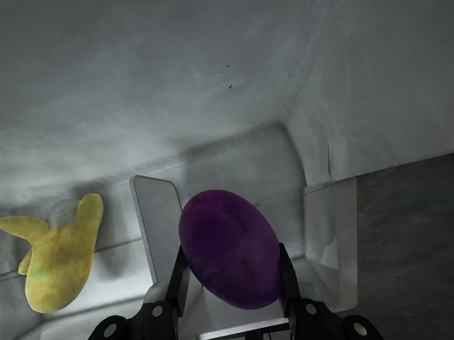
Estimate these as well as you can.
Q: Does the width of the purple plush toy at [226, 251] exceed 2 centimeters?
A: Yes.
Q: How far from the camera would you say the purple plush toy at [226, 251] is? No need to be exact. Answer in a sentence.
A: Along the camera's viewing axis, the purple plush toy at [226, 251] is 10 centimeters out.
Q: Depth estimate for the yellow plush banana at [55, 256], please. No need to be exact. Answer in a sentence.
A: From the lens, the yellow plush banana at [55, 256] is about 18 centimeters away.
